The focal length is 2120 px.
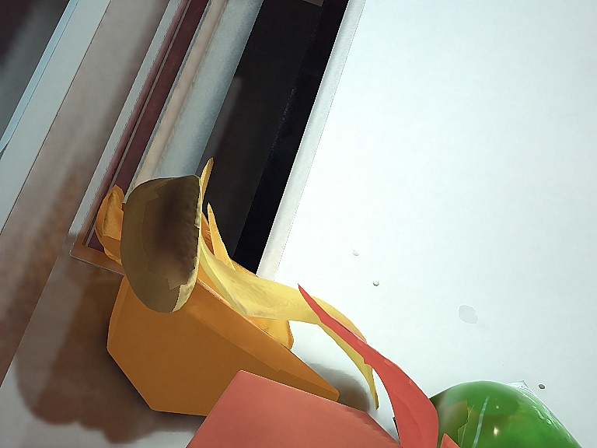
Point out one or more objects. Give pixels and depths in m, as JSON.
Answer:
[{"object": "coral cloth", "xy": [243, 424], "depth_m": 1.299}]

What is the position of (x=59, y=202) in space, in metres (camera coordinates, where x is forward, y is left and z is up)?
(1.273, 0.143, 0.013)

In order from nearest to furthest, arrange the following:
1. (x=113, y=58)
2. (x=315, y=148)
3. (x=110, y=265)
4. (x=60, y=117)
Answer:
(x=60, y=117) → (x=113, y=58) → (x=110, y=265) → (x=315, y=148)

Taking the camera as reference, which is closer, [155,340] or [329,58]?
[155,340]

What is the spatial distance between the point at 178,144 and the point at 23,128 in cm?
53.6

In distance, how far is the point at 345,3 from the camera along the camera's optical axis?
5.693ft

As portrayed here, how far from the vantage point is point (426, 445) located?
1321 mm

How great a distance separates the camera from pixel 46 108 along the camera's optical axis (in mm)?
1055

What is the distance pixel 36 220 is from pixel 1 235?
0.164m

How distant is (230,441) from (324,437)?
58 millimetres

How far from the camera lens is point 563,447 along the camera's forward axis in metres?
1.374

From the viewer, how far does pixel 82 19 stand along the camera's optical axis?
1108 mm

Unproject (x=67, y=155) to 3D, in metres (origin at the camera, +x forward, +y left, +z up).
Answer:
(1.203, 0.131, 0.039)

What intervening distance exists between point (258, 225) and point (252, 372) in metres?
0.190

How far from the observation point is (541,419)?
1382 mm

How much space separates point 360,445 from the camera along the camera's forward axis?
1.304 m

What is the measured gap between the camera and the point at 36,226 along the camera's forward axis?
1.174 m
